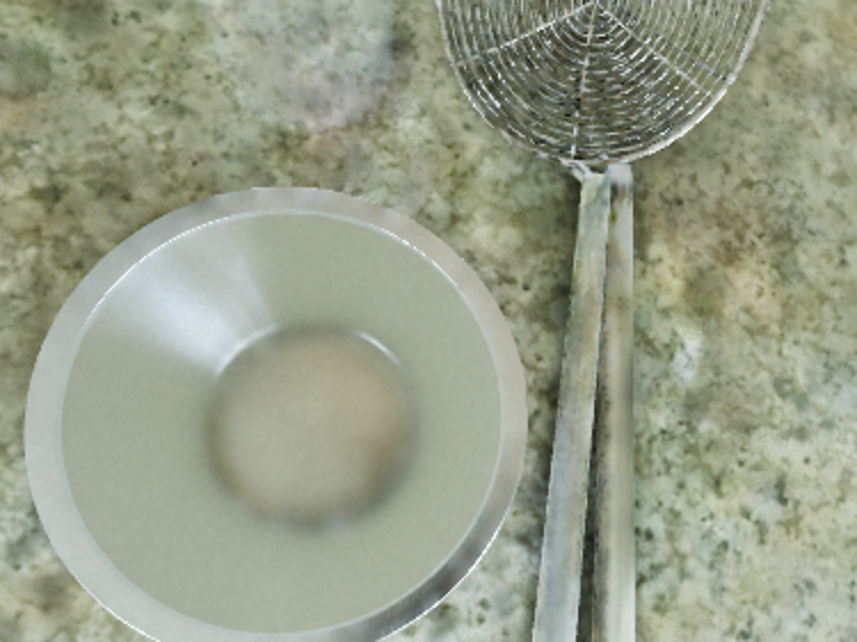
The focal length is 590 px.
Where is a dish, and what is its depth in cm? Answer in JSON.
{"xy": [302, 442], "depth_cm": 21.9}
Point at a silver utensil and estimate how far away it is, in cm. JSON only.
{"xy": [556, 638], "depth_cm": 21.4}
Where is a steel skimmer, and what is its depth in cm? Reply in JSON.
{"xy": [618, 512], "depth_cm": 22.7}
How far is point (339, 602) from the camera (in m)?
0.179
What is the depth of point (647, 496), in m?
0.243
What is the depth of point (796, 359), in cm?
26.5
